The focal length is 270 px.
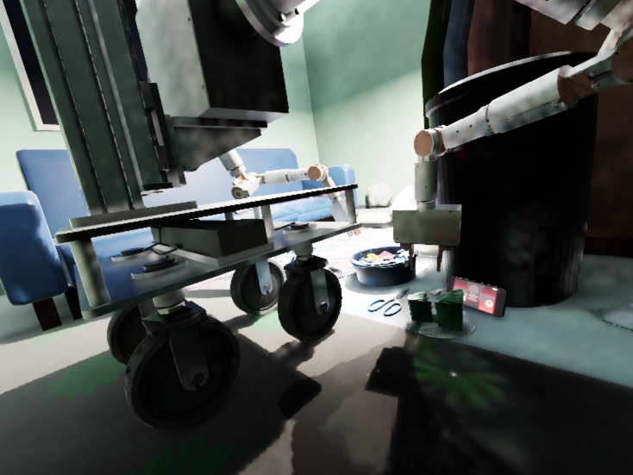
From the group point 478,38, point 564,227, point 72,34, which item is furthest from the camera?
point 478,38

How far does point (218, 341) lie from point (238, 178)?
75.3 centimetres

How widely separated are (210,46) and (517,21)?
3.851 ft

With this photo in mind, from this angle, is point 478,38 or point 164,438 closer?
point 164,438

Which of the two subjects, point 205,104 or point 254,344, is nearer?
point 205,104

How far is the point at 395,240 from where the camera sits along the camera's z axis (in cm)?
66.5

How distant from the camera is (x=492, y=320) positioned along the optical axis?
0.67 m

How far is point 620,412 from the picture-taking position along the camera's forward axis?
1.280ft

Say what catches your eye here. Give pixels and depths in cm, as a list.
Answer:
- clear round lid [440, 334]: 63.6 cm
- scissors [400, 295]: 86.3 cm
- black smartphone [488, 296]: 69.5 cm
- dark round container [379, 275]: 94.0 cm

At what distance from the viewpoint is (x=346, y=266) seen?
1231 mm

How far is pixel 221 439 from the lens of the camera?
17.46 inches

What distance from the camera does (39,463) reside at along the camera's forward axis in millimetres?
449

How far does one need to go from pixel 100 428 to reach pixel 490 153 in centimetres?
99.0

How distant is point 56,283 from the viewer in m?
1.01

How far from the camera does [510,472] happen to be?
0.34 metres

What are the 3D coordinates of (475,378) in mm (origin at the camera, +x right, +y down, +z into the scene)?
(289, 258, 490)

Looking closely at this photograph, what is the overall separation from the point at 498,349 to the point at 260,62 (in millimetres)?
760

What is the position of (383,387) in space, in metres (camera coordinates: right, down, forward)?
(0.124, 0.280, 0.502)
